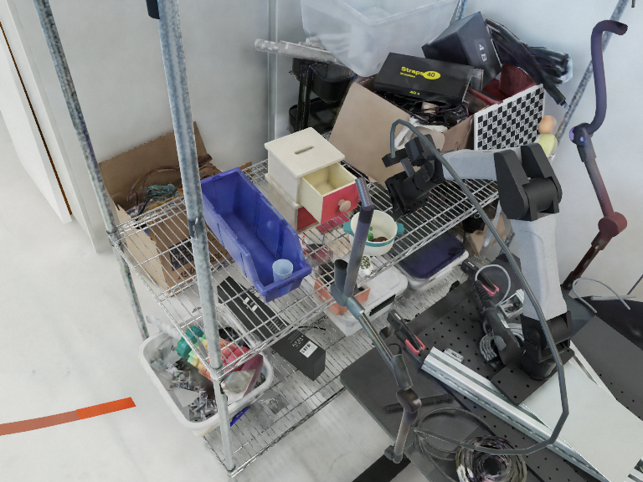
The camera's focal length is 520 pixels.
The depth of the black strap case located at 420,71 is 1.57 metres.
The 3D distance between the wooden drawer box located at 318,182 and the blue plastic bin located at 244,227 comes to 0.24 metres.
From where the picture was taken, the wooden drawer box located at 318,182 is about 1.38 metres away.
Between pixel 470,84 and pixel 366,398, the one closer to the camera is pixel 366,398.
